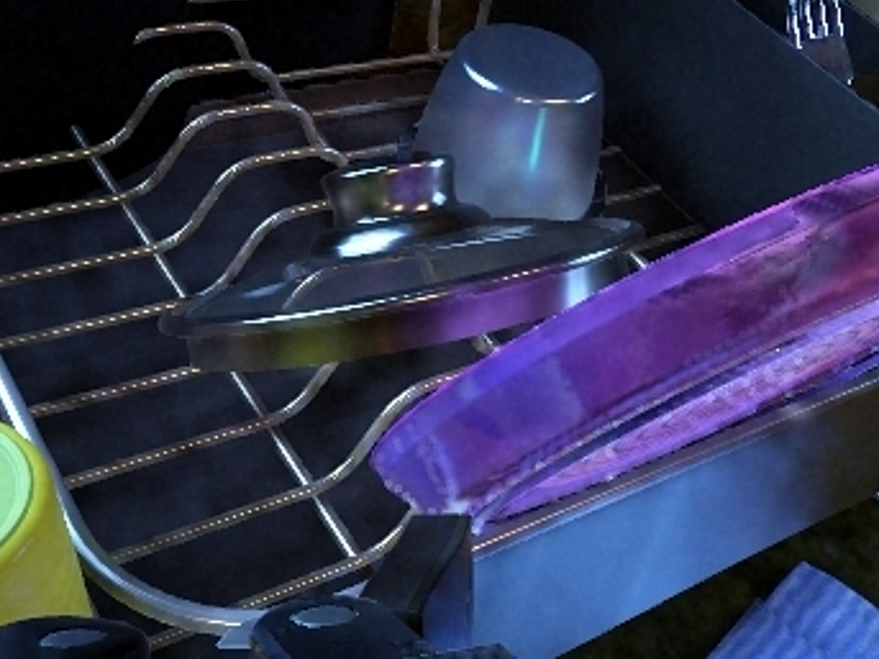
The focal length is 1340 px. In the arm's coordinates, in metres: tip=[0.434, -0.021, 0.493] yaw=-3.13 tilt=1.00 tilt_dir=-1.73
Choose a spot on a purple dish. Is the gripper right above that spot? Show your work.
Purple dish: pixel (680, 326)
Going straight down, the gripper lands: below the picture
Error right in the picture ~ 0.007 m
Error up in the picture ~ 0.090 m
Picture right, in the arm's axes = (cos(yaw), sin(yaw)) = (cos(-3.13), sin(-3.13)) = (-1.000, -0.012)
Picture up, in the arm's axes = (-sin(yaw), cos(yaw)) = (0.012, -1.000)
Move = error right * picture right + error up * picture up = 0.007 * (-1.000, -0.012) + 0.090 * (0.012, -1.000) = (-0.006, -0.090) m
Target = tip + move = (0.434, -0.021) + (-0.006, -0.090) = (0.428, -0.111) m
Length of the move = sqrt((-0.006)**2 + (-0.090)**2) = 0.090 m
Lined up (within 0.02 m)? 0.090 >= 0.02, so no
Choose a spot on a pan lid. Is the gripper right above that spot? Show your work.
Pan lid: pixel (488, 275)
Going straight down, the gripper lands: below the picture
Error right in the picture ~ -0.023 m
Error up in the picture ~ 0.182 m
Picture right, in the arm's axes = (cos(yaw), sin(yaw)) = (cos(-3.13), sin(-3.13)) = (-1.000, -0.012)
Picture up, in the arm's axes = (-sin(yaw), cos(yaw)) = (0.012, -1.000)
Move = error right * picture right + error up * picture up = -0.023 * (-1.000, -0.012) + 0.182 * (0.012, -1.000) = (0.025, -0.182) m
Target = tip + move = (0.434, -0.021) + (0.025, -0.182) = (0.459, -0.203) m
Length of the move = sqrt(0.025**2 + (-0.182)**2) = 0.184 m
Lined up (within 0.02 m)? 0.184 >= 0.02, so no
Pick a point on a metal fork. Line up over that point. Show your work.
Metal fork: pixel (834, 44)
Going straight down, the gripper lands: below the picture
Error right in the picture ~ 0.098 m
Error up in the picture ~ 0.353 m
Picture right, in the arm's axes = (cos(yaw), sin(yaw)) = (cos(-3.13), sin(-3.13)) = (-1.000, -0.012)
Picture up, in the arm's axes = (-sin(yaw), cos(yaw)) = (0.012, -1.000)
Move = error right * picture right + error up * picture up = 0.098 * (-1.000, -0.012) + 0.353 * (0.012, -1.000) = (-0.094, -0.354) m
Target = tip + move = (0.434, -0.021) + (-0.094, -0.354) = (0.340, -0.375) m
Length of the move = sqrt((-0.094)**2 + (-0.354)**2) = 0.366 m
Lined up to begin with (within 0.02 m)? 0.366 >= 0.02, so no
